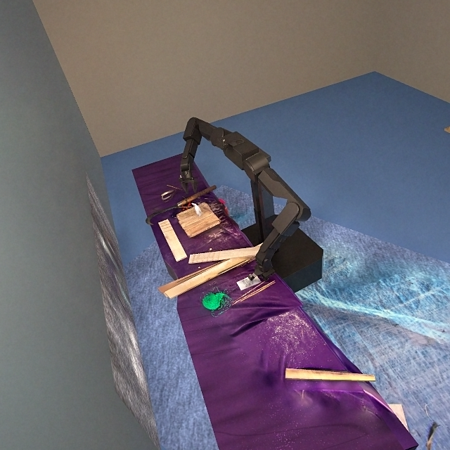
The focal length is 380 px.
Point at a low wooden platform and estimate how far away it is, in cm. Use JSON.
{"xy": [192, 219], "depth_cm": 250.5}
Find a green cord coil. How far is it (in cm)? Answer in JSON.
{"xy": [211, 300], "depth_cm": 203.2}
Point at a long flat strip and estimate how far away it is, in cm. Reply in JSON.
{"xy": [162, 289], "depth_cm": 218.0}
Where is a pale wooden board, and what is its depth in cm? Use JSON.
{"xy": [202, 256], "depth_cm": 231.3}
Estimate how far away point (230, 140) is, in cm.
219.8
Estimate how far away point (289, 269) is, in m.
2.595
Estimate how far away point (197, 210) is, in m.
2.477
